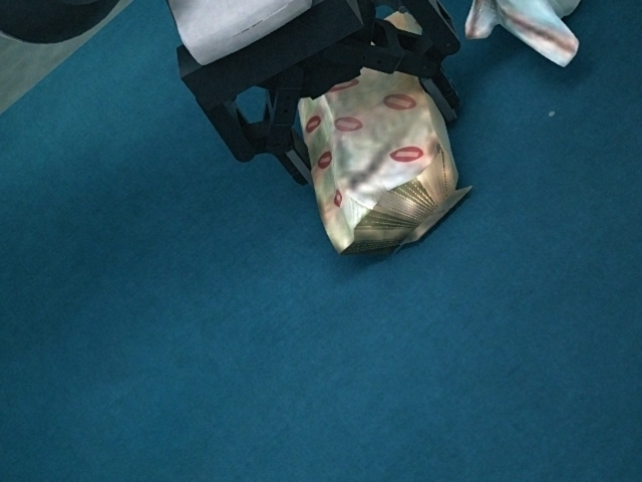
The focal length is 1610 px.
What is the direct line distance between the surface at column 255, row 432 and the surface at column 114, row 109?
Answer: about 331mm
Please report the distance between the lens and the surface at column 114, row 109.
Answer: about 1107mm
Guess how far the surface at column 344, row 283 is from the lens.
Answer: about 895mm
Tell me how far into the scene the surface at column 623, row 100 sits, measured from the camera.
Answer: about 875mm
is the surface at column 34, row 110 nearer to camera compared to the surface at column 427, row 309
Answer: no
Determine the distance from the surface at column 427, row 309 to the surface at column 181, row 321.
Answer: about 165mm
